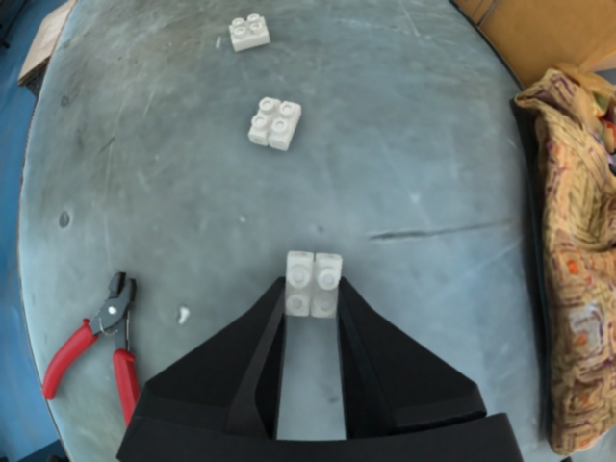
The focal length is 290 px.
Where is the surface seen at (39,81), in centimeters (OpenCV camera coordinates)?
(-79.8, -44.5, 49.5)

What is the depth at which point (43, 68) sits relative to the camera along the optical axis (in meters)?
0.458

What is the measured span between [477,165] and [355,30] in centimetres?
12.0

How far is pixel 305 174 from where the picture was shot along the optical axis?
14.4 centimetres

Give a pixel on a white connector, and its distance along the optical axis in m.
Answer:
(267, 128), 0.136 m

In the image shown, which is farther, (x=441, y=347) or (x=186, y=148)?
(x=186, y=148)

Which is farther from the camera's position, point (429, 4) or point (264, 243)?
point (429, 4)

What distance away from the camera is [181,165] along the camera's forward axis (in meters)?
0.147

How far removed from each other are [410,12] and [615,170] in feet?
0.632

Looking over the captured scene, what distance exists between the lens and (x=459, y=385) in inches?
1.69

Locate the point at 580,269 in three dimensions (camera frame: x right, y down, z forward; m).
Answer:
(0.147, 0.021, 0.103)

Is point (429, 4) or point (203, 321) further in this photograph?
point (429, 4)

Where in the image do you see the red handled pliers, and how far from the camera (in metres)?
(111, 311), 0.124 metres

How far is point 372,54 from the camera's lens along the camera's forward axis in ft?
0.512

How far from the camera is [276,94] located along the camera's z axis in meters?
0.152

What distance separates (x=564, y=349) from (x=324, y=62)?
0.706 ft

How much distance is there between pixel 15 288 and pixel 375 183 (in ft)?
6.227

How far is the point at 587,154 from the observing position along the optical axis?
0.357ft

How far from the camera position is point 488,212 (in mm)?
138
